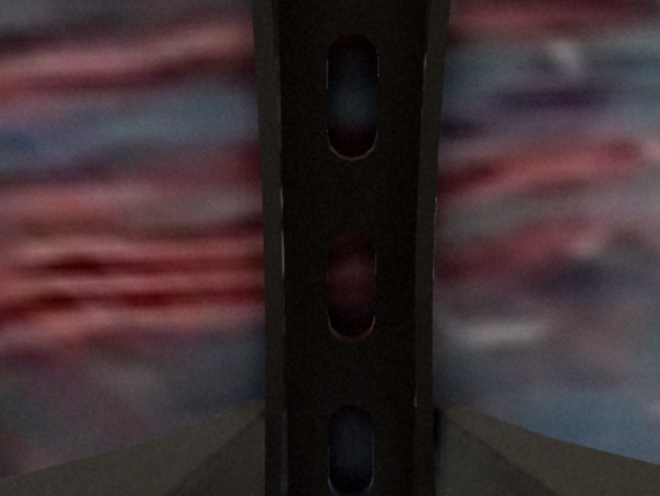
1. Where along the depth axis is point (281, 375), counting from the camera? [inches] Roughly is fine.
Relative to the camera, point (281, 375) sits at a depth of 4 in.
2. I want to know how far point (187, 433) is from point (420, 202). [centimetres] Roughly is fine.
Point (420, 202) lies at a distance from point (187, 433) of about 3 cm.
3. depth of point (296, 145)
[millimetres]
Point (296, 145) is at a depth of 106 mm.
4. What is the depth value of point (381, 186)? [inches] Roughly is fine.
The estimated depth of point (381, 186) from the camera is 4 in.
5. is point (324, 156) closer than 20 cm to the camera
yes
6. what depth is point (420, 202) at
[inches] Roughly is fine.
From the lens, point (420, 202) is about 4 in away.
